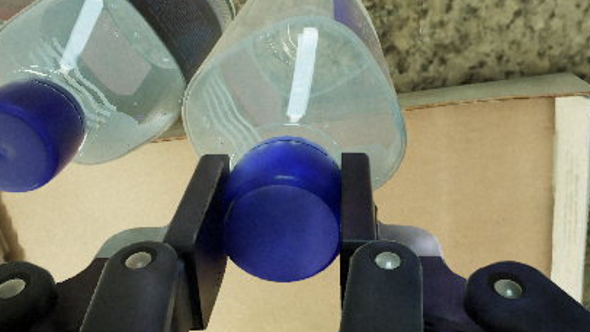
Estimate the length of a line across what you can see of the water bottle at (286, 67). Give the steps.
True span ≈ 5.8 cm
Opposite edges: (207, 55), (393, 84)
Span in pixels = √((393 − 207)² + (84 − 55)²) = 188 px
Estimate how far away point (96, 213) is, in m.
0.366
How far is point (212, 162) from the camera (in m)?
0.124
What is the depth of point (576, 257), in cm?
34.0
